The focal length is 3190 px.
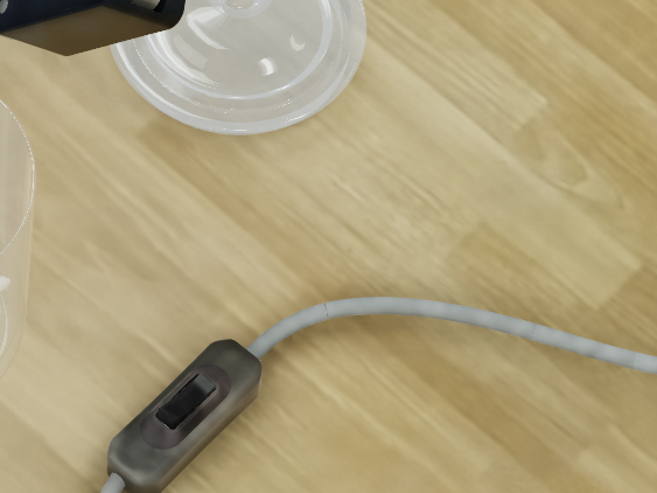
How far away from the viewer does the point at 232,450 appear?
1.07 meters

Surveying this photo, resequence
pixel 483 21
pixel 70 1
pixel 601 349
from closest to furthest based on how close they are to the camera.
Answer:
pixel 70 1 → pixel 601 349 → pixel 483 21

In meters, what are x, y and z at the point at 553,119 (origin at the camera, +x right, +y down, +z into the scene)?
(0.081, -0.046, 1.147)

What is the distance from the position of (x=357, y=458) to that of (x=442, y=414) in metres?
0.03

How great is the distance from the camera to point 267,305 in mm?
1099

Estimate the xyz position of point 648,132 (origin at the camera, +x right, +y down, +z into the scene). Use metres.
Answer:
(0.115, -0.041, 1.147)

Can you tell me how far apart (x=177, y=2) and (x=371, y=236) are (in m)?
0.21

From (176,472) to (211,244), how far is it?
93 millimetres

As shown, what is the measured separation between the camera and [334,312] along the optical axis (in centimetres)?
108.6

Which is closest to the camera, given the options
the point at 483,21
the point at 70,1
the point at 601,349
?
the point at 70,1

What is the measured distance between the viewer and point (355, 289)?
1.10m

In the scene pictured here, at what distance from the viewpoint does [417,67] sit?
3.785ft

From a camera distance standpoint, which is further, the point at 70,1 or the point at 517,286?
the point at 517,286

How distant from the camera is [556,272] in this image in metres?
1.11

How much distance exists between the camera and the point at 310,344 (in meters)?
1.09

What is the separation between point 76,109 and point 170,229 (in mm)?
59

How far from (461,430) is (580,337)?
0.05 metres

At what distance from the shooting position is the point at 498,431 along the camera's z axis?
108.2 centimetres

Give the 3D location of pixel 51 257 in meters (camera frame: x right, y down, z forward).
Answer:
(-0.095, 0.004, 1.102)

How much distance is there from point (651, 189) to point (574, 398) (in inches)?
3.56

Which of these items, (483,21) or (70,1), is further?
(483,21)

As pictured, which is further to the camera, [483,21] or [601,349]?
[483,21]

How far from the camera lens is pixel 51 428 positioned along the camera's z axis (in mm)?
1070
